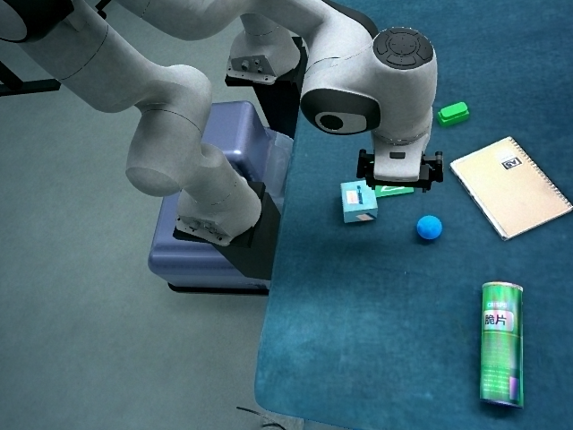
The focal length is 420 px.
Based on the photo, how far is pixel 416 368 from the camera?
2.659ft

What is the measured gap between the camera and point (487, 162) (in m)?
0.949

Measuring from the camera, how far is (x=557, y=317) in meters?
0.793

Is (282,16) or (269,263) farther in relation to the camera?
(269,263)

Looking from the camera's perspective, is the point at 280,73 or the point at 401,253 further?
the point at 280,73

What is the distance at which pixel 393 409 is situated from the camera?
0.789m

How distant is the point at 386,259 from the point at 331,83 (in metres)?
0.493

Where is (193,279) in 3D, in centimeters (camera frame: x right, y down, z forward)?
(-33.5, 23.5, 151.5)

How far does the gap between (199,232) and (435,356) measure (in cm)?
59.4

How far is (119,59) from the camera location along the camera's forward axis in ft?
1.954

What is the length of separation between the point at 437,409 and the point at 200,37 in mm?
739

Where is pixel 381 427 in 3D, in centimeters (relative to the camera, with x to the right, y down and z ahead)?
(17.8, 39.7, 78.1)

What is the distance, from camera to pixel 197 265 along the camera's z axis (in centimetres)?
141.9

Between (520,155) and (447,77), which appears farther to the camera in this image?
(447,77)

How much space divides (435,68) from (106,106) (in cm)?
46.5

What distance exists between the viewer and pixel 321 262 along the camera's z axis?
0.948 meters

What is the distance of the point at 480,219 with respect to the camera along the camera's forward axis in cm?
90.8
